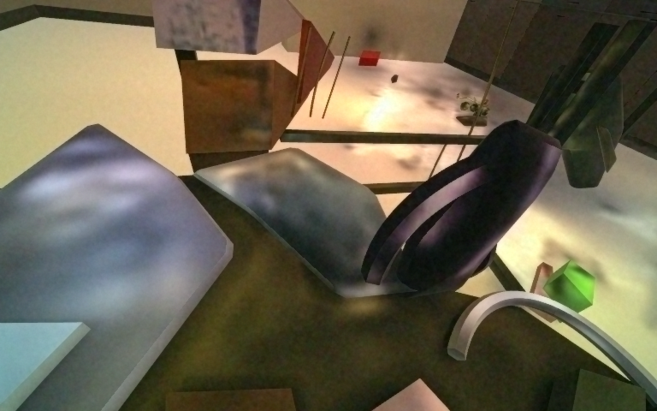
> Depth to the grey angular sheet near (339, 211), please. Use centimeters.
12.7
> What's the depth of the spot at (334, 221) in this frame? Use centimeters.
12.1
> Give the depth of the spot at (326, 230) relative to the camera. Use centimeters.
11.6
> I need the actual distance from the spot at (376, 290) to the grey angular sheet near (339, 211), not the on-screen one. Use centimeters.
4.3
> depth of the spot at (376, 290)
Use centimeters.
10.1
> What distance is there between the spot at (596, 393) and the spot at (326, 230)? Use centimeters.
10.7
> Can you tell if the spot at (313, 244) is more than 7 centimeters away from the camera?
yes
